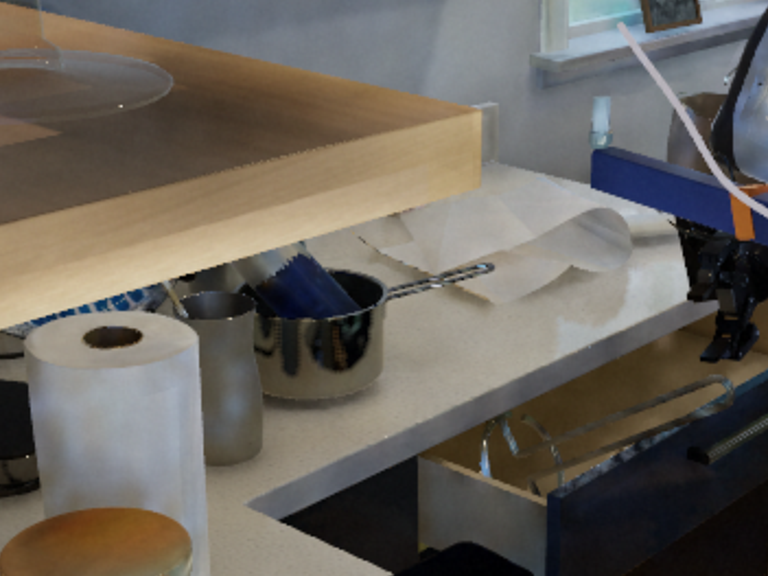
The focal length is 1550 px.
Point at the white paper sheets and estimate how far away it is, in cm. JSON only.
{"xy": [467, 235], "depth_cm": 220.9}
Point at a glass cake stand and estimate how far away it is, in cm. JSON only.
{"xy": [7, 84], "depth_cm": 70.8}
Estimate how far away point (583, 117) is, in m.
2.900
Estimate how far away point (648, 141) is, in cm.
309.9
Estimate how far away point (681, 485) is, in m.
1.806
